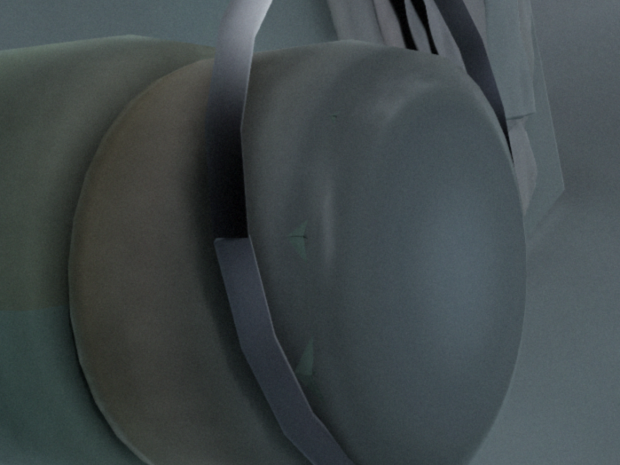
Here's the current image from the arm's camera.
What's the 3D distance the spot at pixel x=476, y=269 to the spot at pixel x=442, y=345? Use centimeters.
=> 1.5
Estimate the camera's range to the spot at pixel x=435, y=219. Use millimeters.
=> 134
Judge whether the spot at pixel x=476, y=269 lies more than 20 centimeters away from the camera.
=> no
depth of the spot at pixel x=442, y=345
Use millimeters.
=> 135
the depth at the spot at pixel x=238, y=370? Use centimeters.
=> 12.2
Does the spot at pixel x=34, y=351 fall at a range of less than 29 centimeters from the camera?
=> yes
